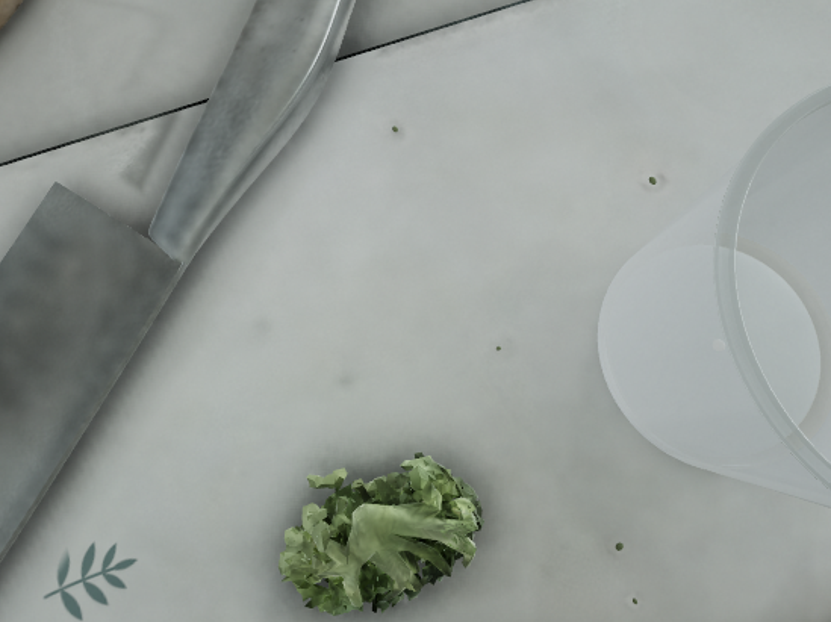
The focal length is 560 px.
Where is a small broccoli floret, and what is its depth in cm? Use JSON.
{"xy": [407, 516], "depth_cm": 10.6}
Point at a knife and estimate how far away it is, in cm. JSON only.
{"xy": [6, 441], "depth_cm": 12.8}
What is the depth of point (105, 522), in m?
0.129
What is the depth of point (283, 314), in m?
0.140
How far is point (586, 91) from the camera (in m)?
0.154
